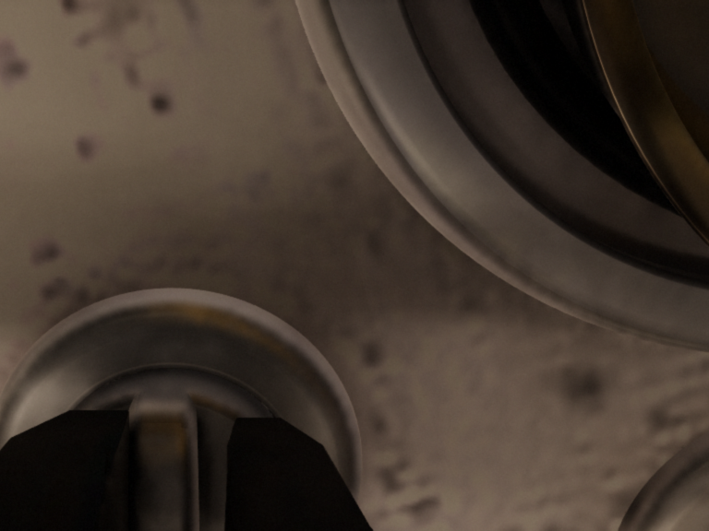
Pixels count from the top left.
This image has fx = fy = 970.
Prompt: hand lined up w/ pixel (691,436) to within 3 cm?
Response: no

Prompt: sideways + vertical offset from gripper axis to pixel (258,298)
Response: right by 1.1 cm, then up by 2.2 cm

Prompt: The gripper needs to line up with pixel (398,289); what side-to-side move does that take?
Response: right by 3.0 cm

Prompt: What's the along-axis gap between the gripper tips and pixel (398,289)?
Response: roughly 1.6 cm

Prompt: How far should the fingers shift up or down, in the wrist frame, to be in line with pixel (398,289)?
Response: up by 2.3 cm

Prompt: How far forward until the jaws are level with pixel (691,436)?
Response: roughly 1.6 cm

